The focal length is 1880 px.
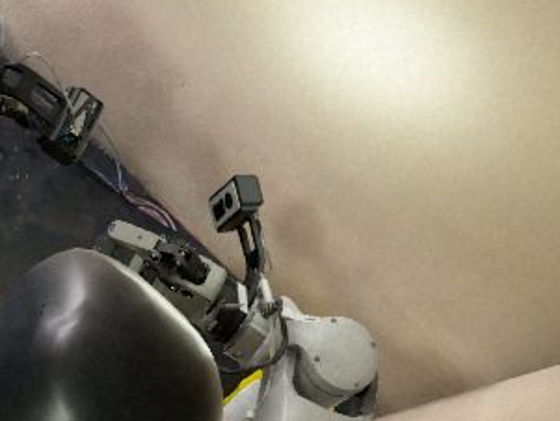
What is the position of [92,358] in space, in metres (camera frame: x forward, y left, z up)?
(1.097, 0.110, -0.087)

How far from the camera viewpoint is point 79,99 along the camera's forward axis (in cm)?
169.4

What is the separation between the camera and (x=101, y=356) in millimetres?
1099

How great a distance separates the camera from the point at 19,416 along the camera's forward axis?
1092mm

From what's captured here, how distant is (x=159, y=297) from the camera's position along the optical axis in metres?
1.191

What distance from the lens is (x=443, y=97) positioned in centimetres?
178.4

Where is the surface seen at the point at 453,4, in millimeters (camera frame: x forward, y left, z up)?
(1689, -154, 183)

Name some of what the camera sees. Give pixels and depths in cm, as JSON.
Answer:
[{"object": "dark cylinder", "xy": [112, 166], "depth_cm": 210.3}]

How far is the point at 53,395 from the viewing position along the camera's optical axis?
108.7cm

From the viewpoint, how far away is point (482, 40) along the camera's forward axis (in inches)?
67.05

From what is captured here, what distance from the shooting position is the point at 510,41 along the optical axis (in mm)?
1688
